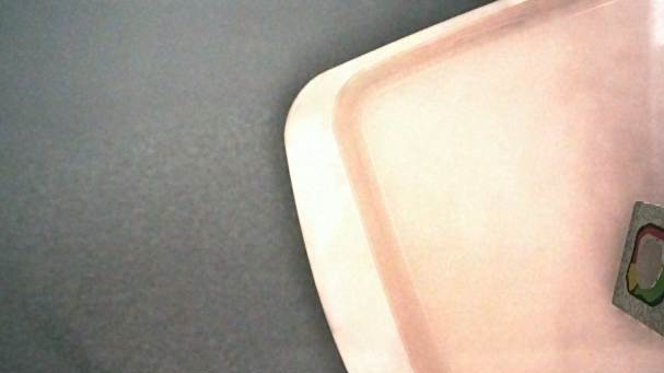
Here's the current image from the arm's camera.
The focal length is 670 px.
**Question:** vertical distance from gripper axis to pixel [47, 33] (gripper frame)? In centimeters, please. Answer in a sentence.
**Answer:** The vertical component of pixel [47, 33]'s offset from the gripper axis, in the wrist image, is 4 cm up.

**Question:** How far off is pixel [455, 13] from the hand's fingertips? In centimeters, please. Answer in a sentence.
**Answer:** Pixel [455, 13] lies roughly 14 cm from the fingertips.

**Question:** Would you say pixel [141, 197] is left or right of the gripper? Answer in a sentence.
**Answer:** Relative to the end effector, pixel [141, 197] falls on the left.

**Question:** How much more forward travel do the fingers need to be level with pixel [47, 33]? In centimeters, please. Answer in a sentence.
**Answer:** The remaining forward travel before the fingers are even with pixel [47, 33] is 13 cm.

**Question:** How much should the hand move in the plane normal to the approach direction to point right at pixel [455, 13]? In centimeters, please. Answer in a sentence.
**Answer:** The alignment correction needed for pixel [455, 13] in the tool frame is 3 cm to the right and 4 cm up.

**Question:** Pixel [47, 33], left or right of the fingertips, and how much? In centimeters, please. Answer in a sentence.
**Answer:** To be in line with pixel [47, 33], the fingertips should slide 10 cm to the left.

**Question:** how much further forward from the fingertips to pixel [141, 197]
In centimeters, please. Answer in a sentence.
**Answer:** To be level with pixel [141, 197], the gripper must still advance 12 cm.

